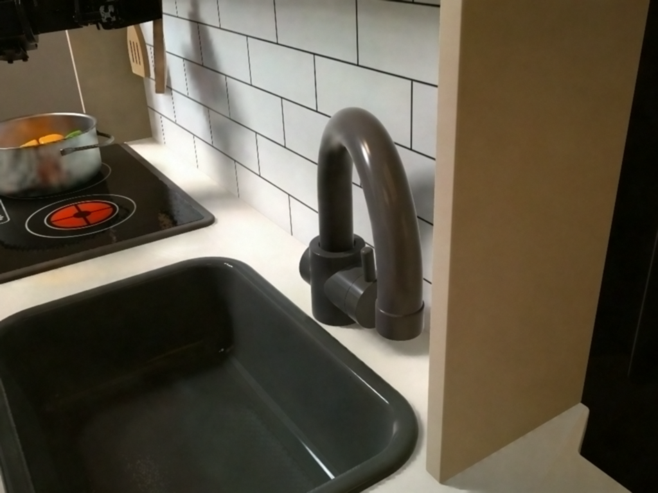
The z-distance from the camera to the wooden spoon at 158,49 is 544 millimeters.
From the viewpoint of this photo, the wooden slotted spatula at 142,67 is 645 millimeters away.
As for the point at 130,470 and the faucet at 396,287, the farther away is the point at 130,470.
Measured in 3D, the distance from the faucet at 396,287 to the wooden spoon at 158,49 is 380 millimeters.
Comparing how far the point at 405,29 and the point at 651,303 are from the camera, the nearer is the point at 405,29.
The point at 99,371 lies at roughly 440 millimeters from the camera.
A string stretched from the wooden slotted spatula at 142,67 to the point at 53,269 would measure 265 millimeters.
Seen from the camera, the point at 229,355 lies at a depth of 466 millimeters.
